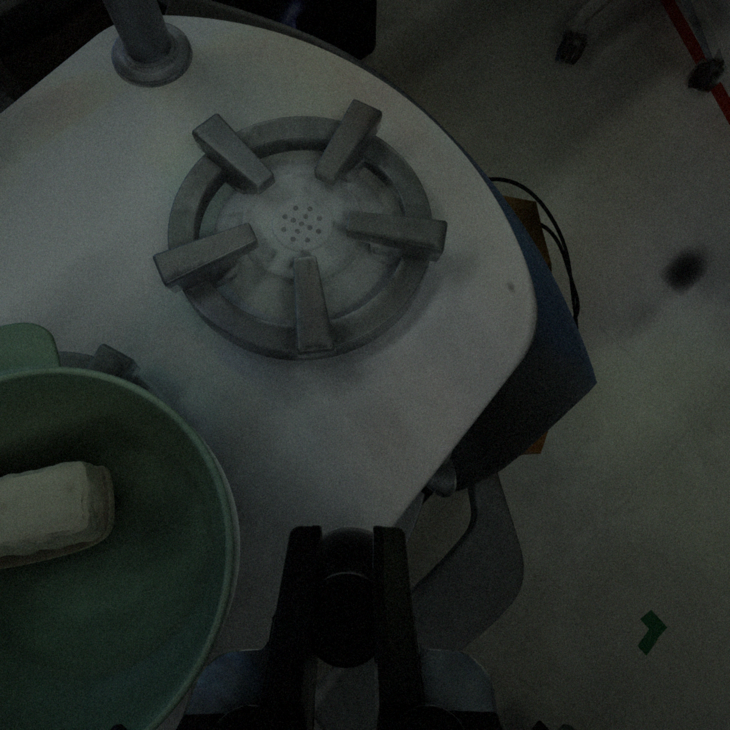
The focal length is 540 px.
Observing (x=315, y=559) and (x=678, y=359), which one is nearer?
(x=315, y=559)

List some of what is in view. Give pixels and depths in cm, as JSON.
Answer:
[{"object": "white toy food", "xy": [56, 505], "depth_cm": 17.5}]

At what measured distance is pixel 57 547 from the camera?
18.7cm

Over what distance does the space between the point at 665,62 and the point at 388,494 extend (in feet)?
5.598

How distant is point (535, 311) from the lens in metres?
0.270

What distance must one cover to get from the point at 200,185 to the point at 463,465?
1.113 feet

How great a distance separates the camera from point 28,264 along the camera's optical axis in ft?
0.890

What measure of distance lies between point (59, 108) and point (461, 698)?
34.0cm

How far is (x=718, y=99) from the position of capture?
4.709ft

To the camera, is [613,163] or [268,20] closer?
[268,20]

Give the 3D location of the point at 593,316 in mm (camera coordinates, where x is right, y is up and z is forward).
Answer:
(530, 112, 1251)

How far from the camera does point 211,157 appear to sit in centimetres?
27.3

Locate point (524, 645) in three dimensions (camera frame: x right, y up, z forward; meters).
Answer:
(0.313, -0.549, 1.054)

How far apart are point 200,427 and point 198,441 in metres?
0.085

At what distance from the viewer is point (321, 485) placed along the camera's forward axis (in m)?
0.245

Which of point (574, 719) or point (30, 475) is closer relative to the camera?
point (30, 475)

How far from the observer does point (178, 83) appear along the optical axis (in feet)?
0.994

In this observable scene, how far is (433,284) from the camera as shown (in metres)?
0.273
